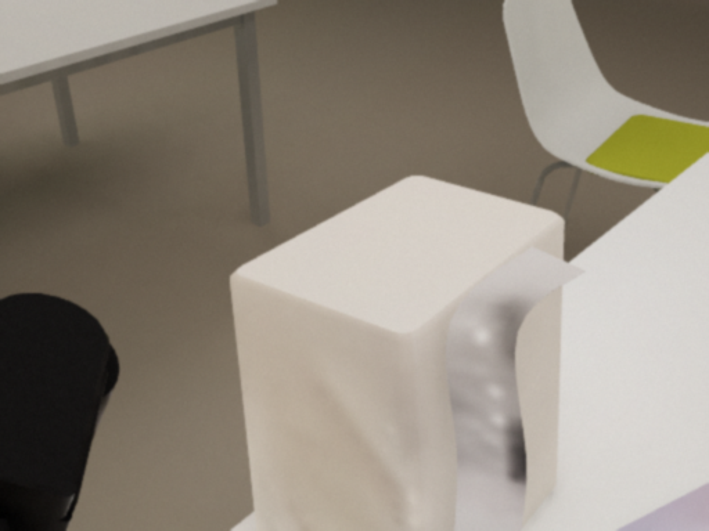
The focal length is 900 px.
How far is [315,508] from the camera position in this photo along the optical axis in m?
0.727

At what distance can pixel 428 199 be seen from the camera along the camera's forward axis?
30.11 inches

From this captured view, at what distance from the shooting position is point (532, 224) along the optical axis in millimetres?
722

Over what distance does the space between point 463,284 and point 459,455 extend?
124mm

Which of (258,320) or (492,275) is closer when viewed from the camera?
(492,275)

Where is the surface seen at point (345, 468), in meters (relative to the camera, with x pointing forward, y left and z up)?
(0.680, 0.007, -0.154)

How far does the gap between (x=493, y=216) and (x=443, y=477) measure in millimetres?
215

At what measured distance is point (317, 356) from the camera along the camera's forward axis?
64.4 centimetres

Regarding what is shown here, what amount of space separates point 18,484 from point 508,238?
0.404 metres

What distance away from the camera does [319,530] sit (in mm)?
736

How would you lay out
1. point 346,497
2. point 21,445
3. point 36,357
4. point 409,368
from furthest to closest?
point 346,497
point 409,368
point 36,357
point 21,445

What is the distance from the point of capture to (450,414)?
0.654m

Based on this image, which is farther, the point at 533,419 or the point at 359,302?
the point at 533,419

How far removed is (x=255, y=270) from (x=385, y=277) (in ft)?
0.320

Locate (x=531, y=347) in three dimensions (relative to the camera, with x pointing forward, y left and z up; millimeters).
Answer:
(739, -146, -68)

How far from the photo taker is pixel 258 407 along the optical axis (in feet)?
2.341

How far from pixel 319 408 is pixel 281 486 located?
0.363ft

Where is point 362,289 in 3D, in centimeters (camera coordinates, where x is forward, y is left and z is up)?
(64.2, -0.5, -1.7)

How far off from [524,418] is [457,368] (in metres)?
0.172

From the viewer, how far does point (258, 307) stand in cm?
65.9

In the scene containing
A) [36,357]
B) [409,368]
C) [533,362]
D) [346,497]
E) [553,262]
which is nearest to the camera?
[36,357]

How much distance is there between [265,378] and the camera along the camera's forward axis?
69.2cm

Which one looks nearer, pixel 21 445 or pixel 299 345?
pixel 21 445
